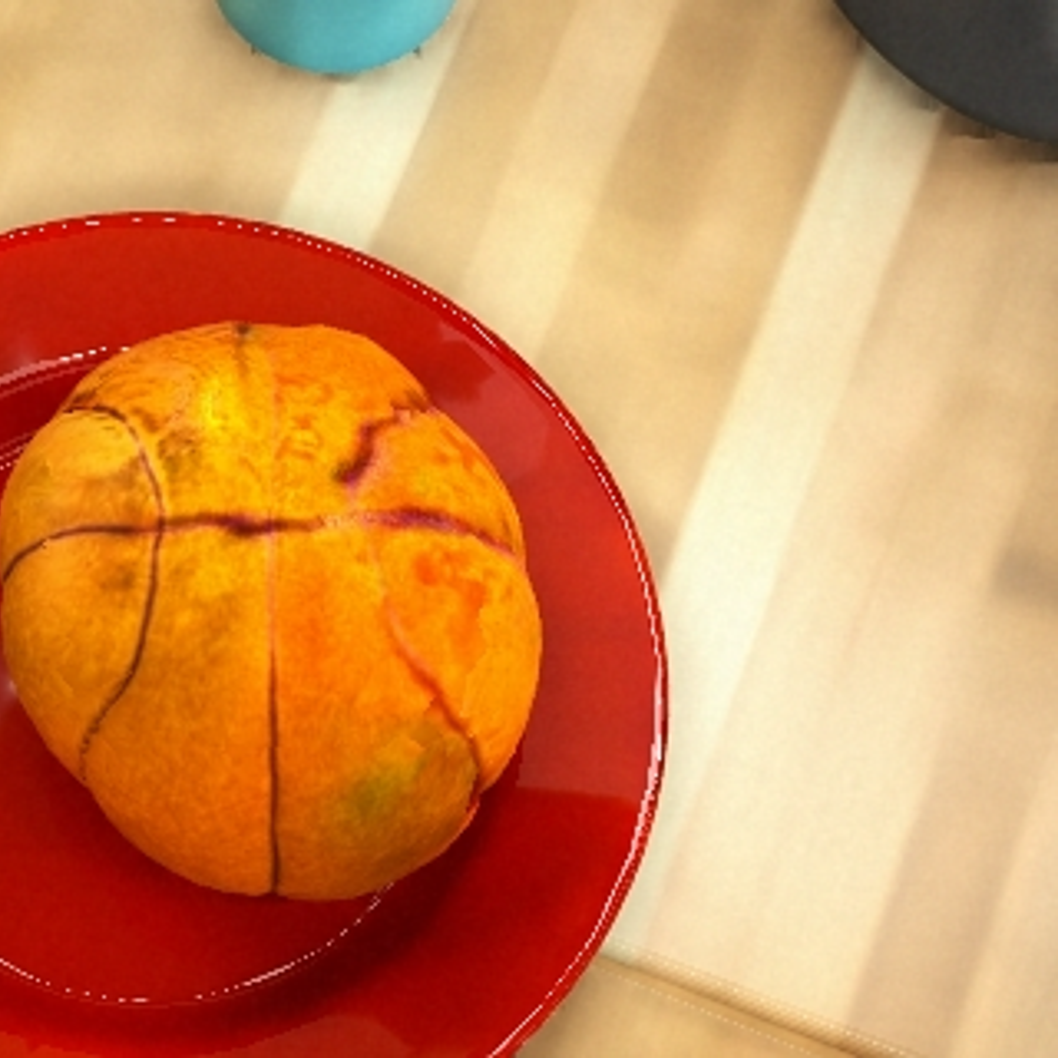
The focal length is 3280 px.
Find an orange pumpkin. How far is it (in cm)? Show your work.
Location: (345, 686)
Opposite edges: (72, 390), (468, 826)
Apparent size = sqrt((468 - 72)^2 + (826 - 390)^2) = 589 px
Physical size ≈ 13.8 cm
Distance = focal length * physical size / apparent size = 3280 * 13.8 / 589 = 76.8 cm
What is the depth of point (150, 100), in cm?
90.1
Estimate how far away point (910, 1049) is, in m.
0.800
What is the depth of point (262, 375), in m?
0.759
